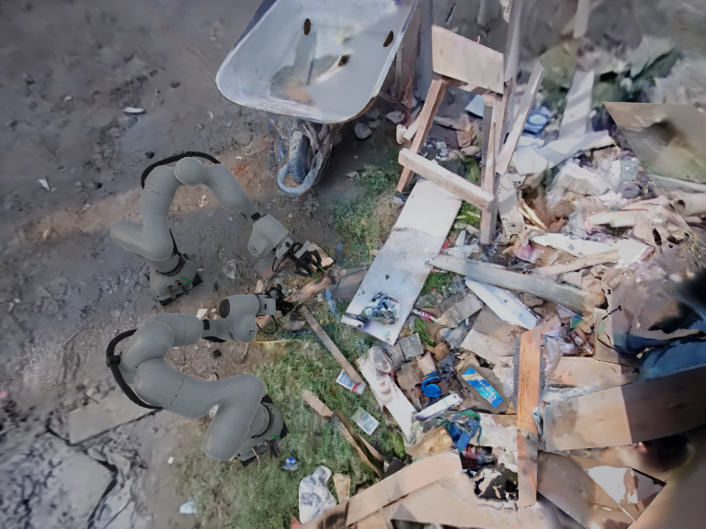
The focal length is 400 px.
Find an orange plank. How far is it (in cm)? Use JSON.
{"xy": [525, 424], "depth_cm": 118.9}
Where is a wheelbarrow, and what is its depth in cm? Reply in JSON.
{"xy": [301, 57], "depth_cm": 188.3}
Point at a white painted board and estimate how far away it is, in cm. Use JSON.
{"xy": [392, 269], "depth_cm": 172.5}
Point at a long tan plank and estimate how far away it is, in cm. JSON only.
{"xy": [354, 505], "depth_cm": 130.0}
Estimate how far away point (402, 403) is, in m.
1.449
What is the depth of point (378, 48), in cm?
184.8
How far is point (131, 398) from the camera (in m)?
1.091
